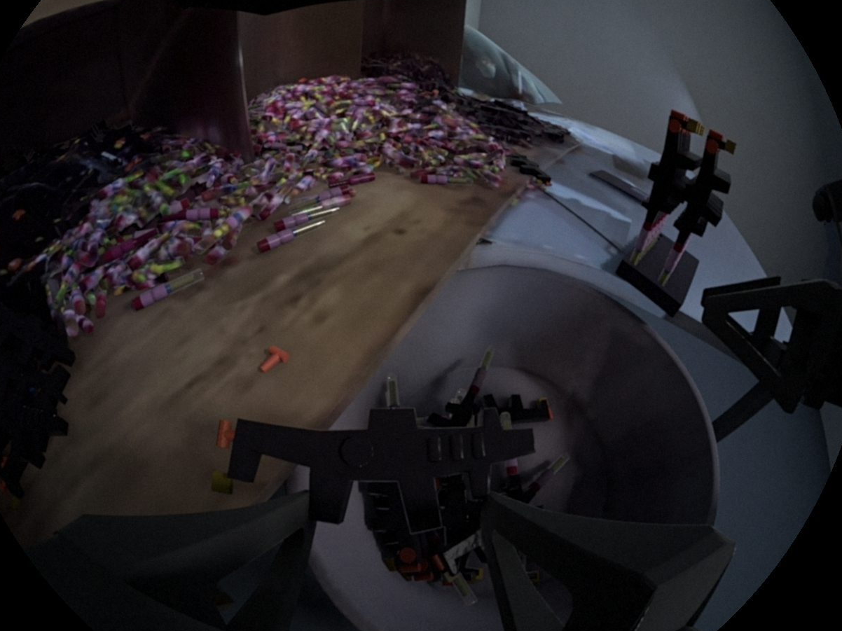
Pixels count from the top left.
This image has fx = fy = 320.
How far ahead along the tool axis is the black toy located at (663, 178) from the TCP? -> Looks like 4.2 inches.
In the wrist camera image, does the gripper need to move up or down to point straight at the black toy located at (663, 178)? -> Up in the wrist-cam view.
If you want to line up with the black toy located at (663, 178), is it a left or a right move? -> Should be right.
